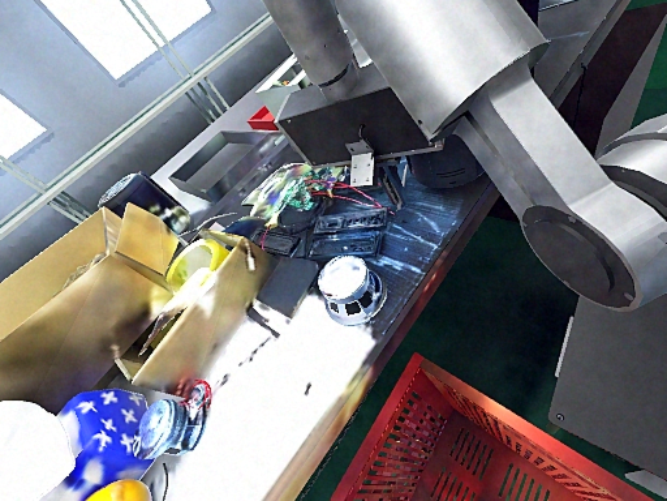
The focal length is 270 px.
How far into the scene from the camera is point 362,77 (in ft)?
0.81

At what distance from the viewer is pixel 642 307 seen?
62.1 centimetres

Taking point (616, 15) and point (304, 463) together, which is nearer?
point (304, 463)

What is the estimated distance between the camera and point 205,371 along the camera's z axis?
361mm

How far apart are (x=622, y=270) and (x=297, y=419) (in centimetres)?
28.1

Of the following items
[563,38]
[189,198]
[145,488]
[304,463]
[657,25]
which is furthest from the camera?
[657,25]

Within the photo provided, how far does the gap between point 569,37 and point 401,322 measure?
0.56 metres

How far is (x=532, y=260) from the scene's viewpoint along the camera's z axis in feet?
3.65

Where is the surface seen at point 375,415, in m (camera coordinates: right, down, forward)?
(0.158, 0.615, 1.024)

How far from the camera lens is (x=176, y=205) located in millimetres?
651

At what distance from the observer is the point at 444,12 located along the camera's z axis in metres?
0.11

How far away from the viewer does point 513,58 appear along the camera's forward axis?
10.8 cm

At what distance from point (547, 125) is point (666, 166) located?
0.04 meters

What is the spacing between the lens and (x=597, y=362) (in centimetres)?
60.0

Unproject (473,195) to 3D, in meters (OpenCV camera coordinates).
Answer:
(0.179, -0.071, 0.351)

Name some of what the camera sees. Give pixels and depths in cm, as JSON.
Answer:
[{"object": "red plastic crate", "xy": [444, 402], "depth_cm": 83.4}, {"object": "smaller loudspeaker", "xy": [177, 419], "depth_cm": 30.5}, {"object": "flat multicoloured sheet", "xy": [301, 168], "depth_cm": 58.0}]

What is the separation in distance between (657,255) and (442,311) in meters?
1.13

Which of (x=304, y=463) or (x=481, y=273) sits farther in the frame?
(x=481, y=273)
